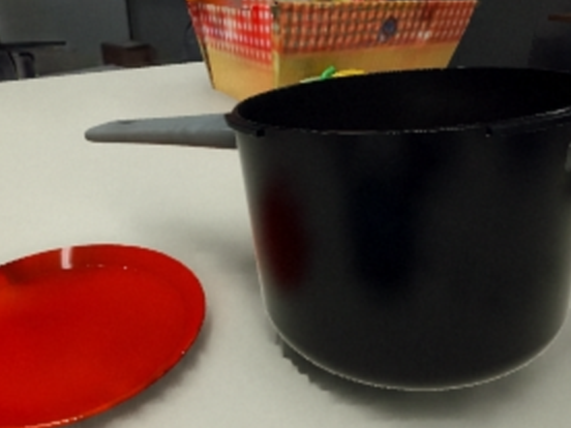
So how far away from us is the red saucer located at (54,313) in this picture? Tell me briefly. Around 189 mm.
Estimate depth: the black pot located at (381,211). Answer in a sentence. Its depth is about 115 mm.
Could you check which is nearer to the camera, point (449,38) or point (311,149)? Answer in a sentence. Point (311,149) is closer.
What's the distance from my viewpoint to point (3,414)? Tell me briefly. Estimated at 147 mm.
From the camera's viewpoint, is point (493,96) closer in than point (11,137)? yes
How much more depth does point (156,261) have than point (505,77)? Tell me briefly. 33 mm, approximately.
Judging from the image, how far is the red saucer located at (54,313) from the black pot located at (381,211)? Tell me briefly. About 139 mm apart.
